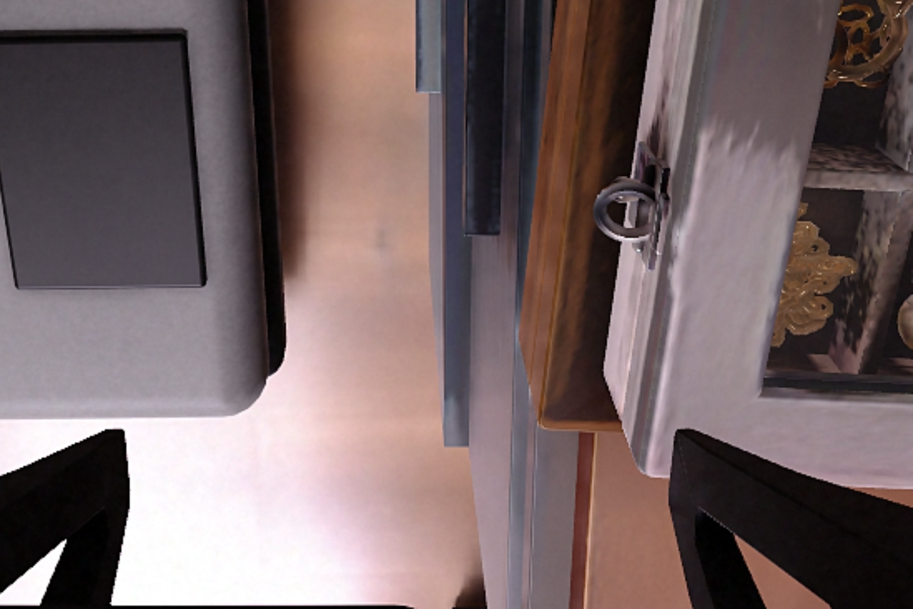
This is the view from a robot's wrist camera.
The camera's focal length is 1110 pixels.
How much approach distance remains between the fingertips and the point at (503,446)? Reply in plain English.
Answer: Ignoring sideways offset, the point at (503,446) is ahead of the fingertips along the gripper's axis by 194 mm.
need to line the fingers up with the point at (503,446), which way, left or right? Reply in plain English.
Answer: With respect to the fingers, the point at (503,446) is located on the right.
